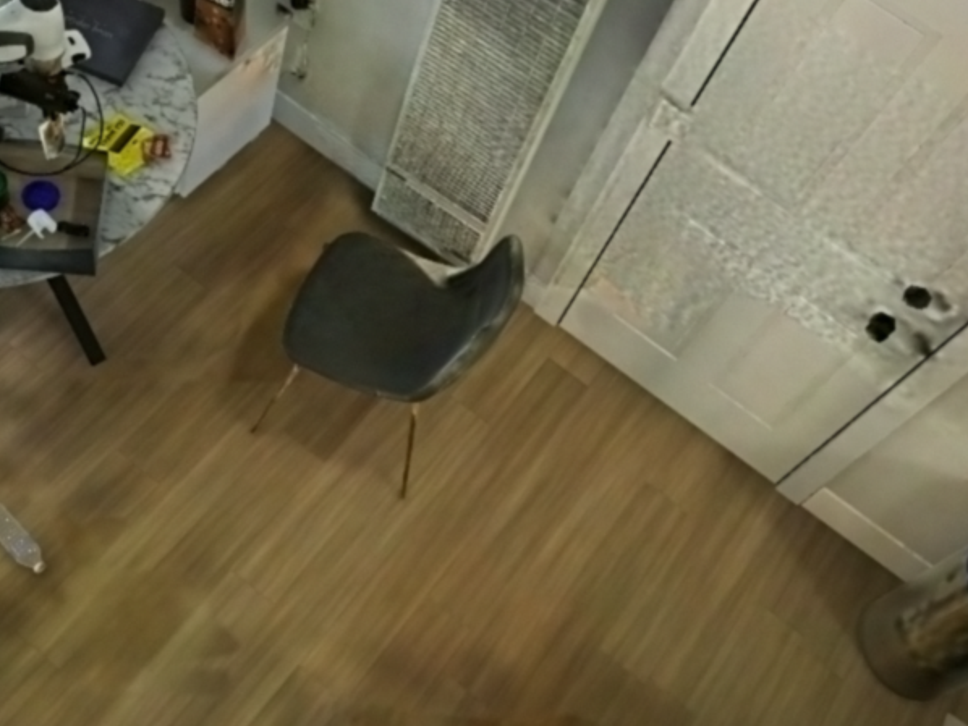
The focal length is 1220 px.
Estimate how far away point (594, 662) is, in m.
3.285
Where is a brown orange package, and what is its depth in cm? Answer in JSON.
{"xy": [230, 12], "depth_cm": 312.7}
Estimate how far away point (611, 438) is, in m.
3.637
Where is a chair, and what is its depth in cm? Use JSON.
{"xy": [424, 324], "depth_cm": 318.0}
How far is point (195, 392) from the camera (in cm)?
346.3
